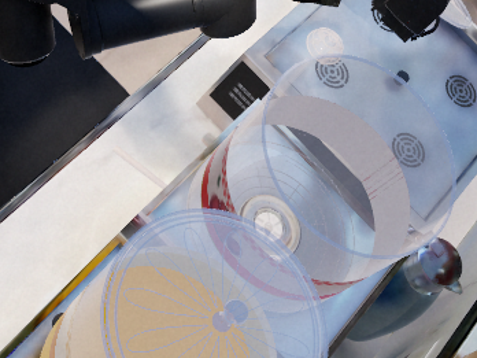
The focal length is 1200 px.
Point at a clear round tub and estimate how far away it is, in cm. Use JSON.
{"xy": [370, 174], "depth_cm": 187.4}
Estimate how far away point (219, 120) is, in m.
2.266
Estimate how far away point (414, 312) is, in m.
2.051
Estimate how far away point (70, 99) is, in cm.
280.9
